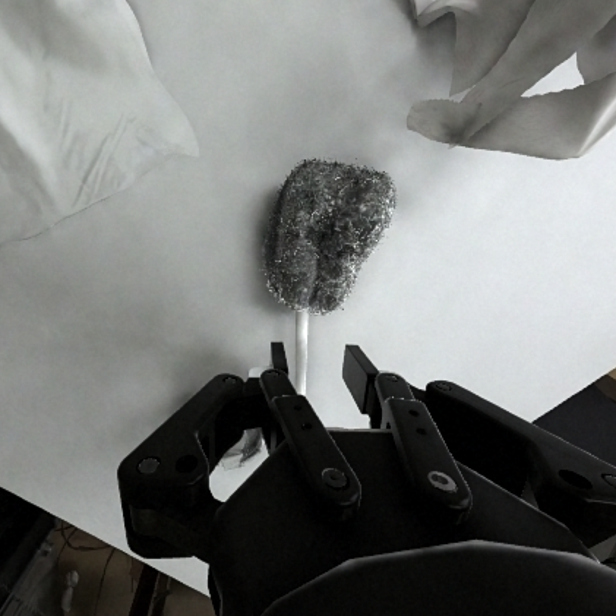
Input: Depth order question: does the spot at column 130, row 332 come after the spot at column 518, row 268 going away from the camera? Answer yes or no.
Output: No.
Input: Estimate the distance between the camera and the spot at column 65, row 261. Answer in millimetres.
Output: 188 millimetres.
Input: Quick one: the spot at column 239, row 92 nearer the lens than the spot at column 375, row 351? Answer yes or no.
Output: Yes.
